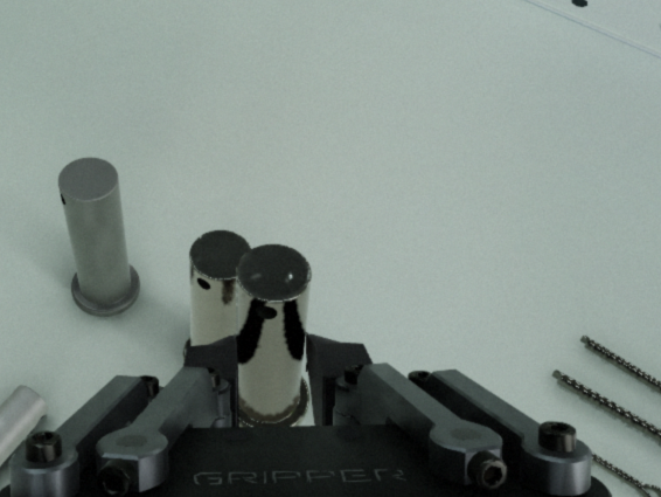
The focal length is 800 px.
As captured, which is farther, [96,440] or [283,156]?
[283,156]

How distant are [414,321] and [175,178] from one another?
120 millimetres

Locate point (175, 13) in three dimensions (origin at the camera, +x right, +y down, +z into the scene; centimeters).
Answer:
(-8.3, -12.4, 41.4)

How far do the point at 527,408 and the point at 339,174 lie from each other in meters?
0.13

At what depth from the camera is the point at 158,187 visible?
341 millimetres

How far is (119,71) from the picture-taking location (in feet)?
1.25

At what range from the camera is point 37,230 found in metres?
0.32

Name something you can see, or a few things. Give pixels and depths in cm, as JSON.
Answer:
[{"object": "thick pin", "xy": [88, 230], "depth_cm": 26.1}, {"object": "cotter pin", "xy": [583, 393], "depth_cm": 30.3}]

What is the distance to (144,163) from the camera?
34.8 centimetres

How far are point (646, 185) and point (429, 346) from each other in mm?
142

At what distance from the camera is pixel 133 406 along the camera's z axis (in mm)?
145

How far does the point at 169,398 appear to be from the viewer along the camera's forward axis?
0.14 m

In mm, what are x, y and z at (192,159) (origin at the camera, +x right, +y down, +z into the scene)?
(-63, -40, 353)

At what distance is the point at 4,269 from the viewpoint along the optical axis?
1.000 ft

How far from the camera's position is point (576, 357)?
0.32 meters

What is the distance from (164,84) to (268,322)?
21.1cm
